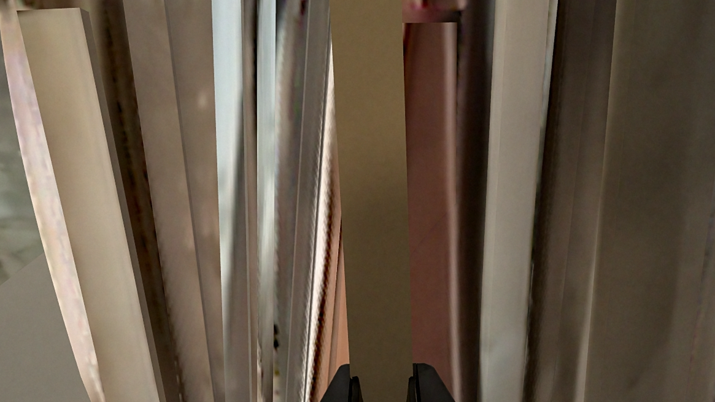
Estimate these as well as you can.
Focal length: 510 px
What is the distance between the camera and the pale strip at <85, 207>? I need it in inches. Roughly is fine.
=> 7 inches
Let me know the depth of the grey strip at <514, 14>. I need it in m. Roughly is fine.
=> 0.20 metres
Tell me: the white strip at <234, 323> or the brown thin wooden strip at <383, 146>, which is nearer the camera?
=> The brown thin wooden strip
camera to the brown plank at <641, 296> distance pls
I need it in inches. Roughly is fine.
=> 8 inches
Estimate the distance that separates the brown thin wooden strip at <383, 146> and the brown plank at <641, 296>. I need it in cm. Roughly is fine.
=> 17 centimetres
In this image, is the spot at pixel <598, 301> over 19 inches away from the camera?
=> Nope
